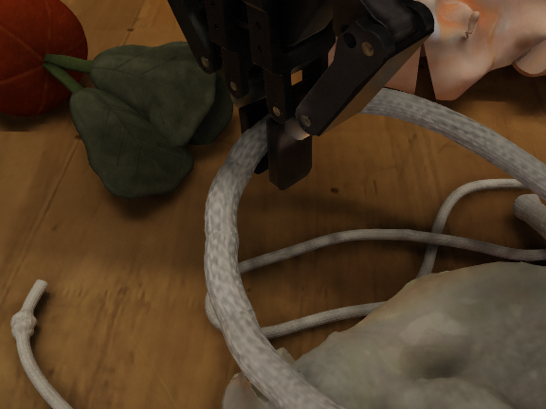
[INFO] distance from camera to the thin white rope at (401,234) (centimetres): 28.9
[INFO] closer: point (495,197) or point (400,376): point (400,376)
[INFO] direct distance the plush radish toy at (181,109)–the thin white rope at (401,234) (centimetres): 14.5
[INFO] the plush radish toy at (181,109) camera distance (centimetres): 33.2
[INFO] point (104,253) z distance from camera (centimetres): 30.1
[INFO] point (400,376) to point (104,253) straight line (centimetres): 17.6
